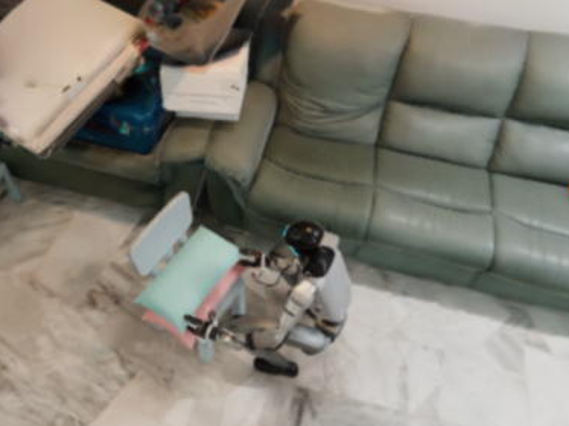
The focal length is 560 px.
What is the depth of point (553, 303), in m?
2.61
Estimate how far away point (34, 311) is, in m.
2.68
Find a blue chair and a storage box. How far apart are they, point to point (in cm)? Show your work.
Blue chair: pixel (166, 230), depth ≈ 231.5 cm
Storage box: pixel (219, 67), depth ≈ 250.3 cm
Gap across the image ≈ 74.1 cm
Depth gap = 250.3 - 231.5 = 18.8 cm
Straight-line distance = √(gap across the image² + depth gap²) = √(74.1² + 18.8²) = 76.4 cm
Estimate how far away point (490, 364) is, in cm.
254.2
